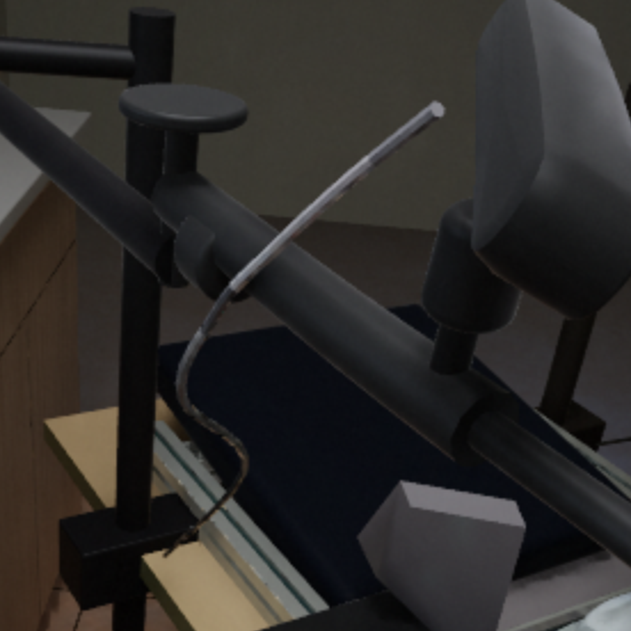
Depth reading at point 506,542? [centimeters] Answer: Roughly 84 centimeters.
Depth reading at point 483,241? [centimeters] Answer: Roughly 24 centimeters.
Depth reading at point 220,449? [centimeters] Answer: Roughly 112 centimeters.
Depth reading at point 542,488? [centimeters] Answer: Roughly 32 centimeters.
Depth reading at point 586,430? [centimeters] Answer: Roughly 140 centimeters.
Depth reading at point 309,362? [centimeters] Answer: Roughly 127 centimeters.
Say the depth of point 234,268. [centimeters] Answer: Roughly 45 centimeters.
